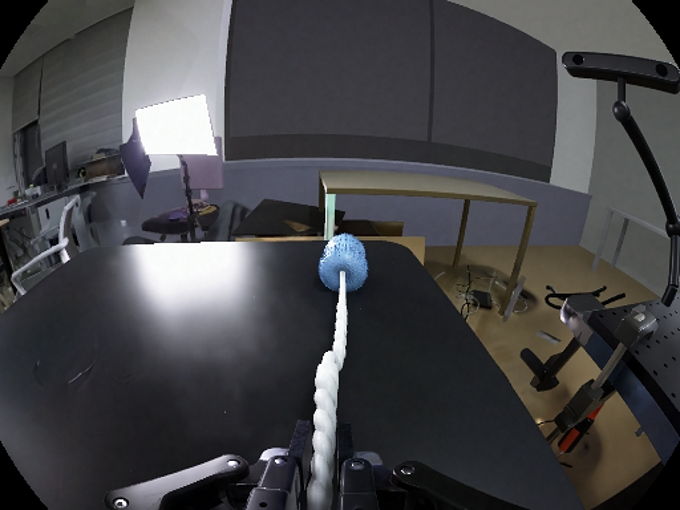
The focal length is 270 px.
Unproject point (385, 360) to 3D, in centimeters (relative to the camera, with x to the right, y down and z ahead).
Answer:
(3.9, 9.0, 21.4)

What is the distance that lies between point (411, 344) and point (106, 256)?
0.536 meters

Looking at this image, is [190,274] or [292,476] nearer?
[292,476]

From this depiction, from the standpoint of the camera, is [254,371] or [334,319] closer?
[254,371]

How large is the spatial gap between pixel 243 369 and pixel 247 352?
2.1 centimetres

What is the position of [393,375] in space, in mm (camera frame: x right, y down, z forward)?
(44, 98, 199)

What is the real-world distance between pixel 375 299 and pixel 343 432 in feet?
0.652

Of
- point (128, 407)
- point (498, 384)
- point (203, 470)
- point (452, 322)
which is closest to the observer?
point (203, 470)

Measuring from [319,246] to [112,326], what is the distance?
0.332 meters

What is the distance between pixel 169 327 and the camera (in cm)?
23.2

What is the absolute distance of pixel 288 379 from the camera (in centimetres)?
19.2

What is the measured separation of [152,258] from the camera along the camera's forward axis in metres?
0.378

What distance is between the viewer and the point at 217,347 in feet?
0.710

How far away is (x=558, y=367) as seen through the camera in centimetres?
28.7

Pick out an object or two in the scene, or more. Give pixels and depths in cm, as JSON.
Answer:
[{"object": "brush", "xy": [338, 260], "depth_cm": 29.5}]

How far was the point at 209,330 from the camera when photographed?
237mm

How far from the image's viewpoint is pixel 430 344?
0.232 metres

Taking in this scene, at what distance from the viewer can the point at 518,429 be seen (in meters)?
0.136
